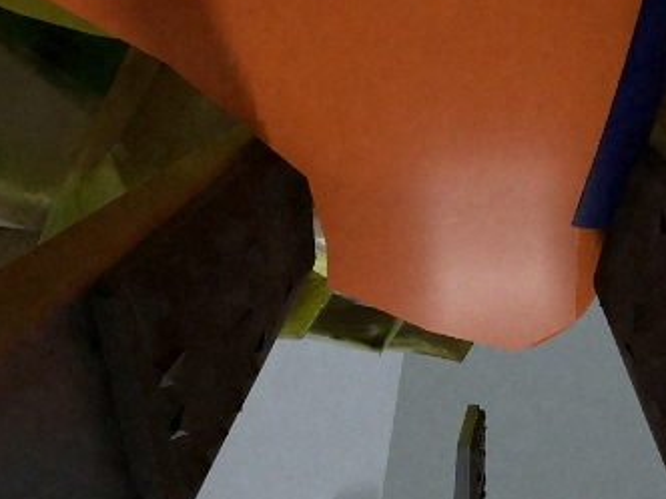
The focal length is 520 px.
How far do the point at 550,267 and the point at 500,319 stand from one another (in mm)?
15

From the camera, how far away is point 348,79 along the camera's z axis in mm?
54

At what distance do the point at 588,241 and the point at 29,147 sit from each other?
289mm

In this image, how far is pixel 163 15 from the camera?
0.174 feet

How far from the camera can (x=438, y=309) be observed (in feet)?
0.27

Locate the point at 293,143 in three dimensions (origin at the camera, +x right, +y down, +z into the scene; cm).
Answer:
(-0.4, -1.3, 6.2)

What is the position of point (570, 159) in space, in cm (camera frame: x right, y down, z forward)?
(2.8, -1.0, 5.6)

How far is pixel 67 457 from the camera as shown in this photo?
39 millimetres

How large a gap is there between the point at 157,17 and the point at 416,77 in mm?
26

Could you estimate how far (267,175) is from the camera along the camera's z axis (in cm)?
6.3

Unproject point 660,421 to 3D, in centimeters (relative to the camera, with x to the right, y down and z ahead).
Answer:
(3.2, 1.7, 4.7)

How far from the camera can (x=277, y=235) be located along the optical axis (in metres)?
0.07

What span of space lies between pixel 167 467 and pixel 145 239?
18mm

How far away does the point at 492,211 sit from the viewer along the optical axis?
0.07m

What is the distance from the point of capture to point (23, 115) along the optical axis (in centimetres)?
28.3

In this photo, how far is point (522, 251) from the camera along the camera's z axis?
0.228 ft

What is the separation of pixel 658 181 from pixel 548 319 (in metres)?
0.04

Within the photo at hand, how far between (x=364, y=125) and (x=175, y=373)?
0.101ft
